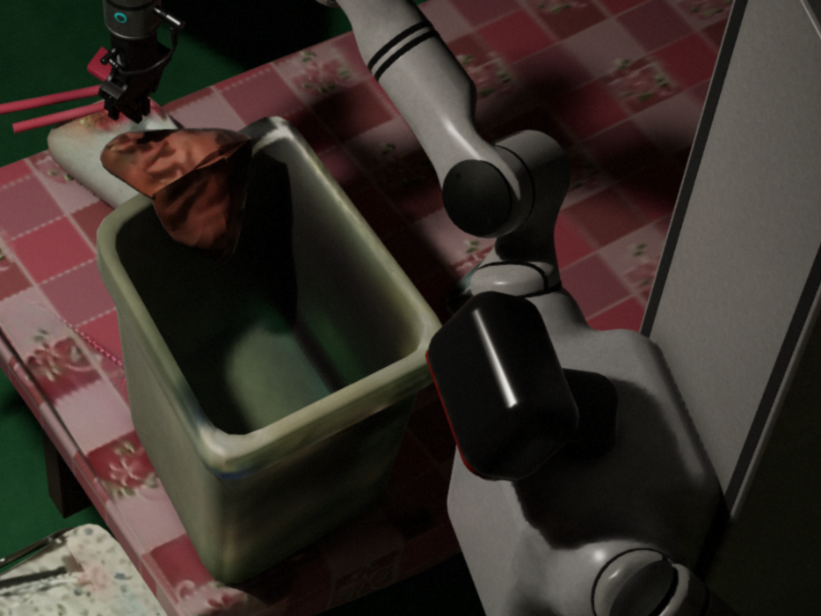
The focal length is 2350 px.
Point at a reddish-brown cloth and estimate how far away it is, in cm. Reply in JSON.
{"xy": [156, 166], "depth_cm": 242.0}
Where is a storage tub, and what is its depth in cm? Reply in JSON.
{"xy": [244, 407], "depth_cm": 259.9}
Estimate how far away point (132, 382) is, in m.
2.48
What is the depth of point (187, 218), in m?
2.44
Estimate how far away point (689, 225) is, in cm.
197.8
